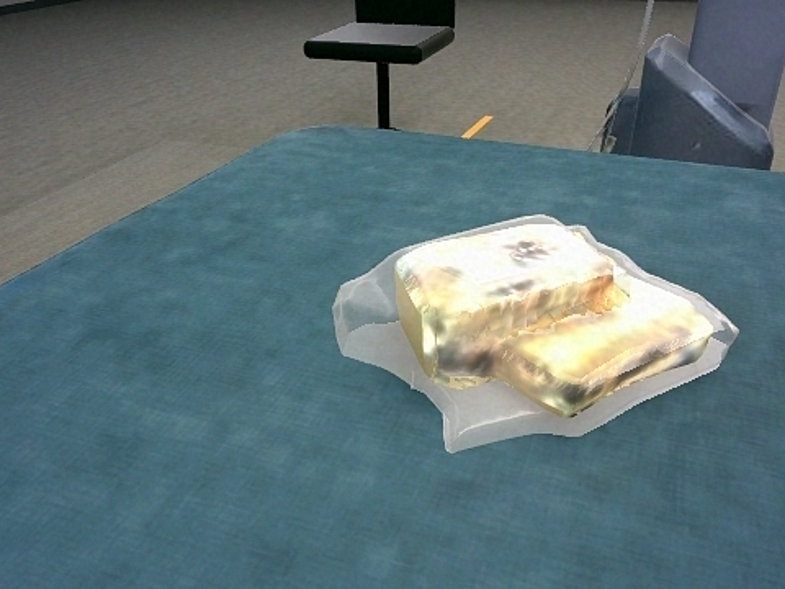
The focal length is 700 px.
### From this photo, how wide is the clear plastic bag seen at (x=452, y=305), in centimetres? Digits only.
12.9

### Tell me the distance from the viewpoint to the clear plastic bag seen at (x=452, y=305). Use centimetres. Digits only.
24.9

